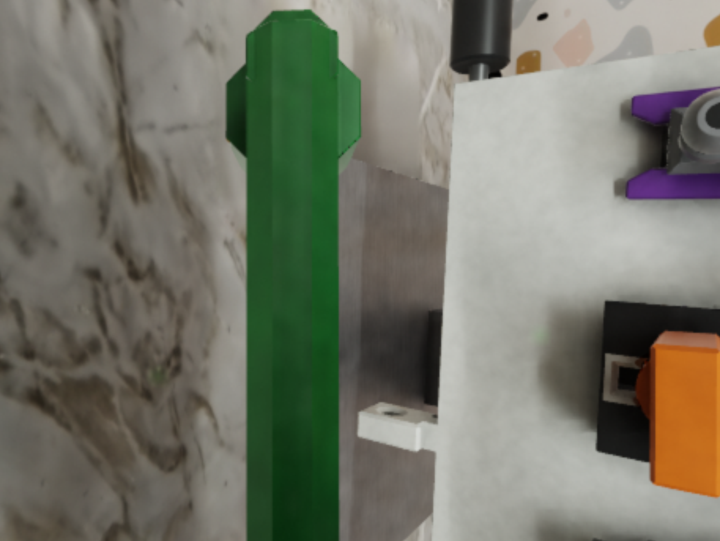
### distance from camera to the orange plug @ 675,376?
Estimated at 12.9 cm.

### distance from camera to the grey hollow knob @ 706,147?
Estimated at 14.6 cm.

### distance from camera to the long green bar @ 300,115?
Estimated at 8.1 cm.

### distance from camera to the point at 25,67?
Estimated at 14.0 cm.

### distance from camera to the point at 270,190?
Estimated at 8.0 cm.

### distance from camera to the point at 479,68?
Estimated at 20.2 cm.

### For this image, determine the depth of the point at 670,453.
The point at 670,453 sits about 13.0 cm away.

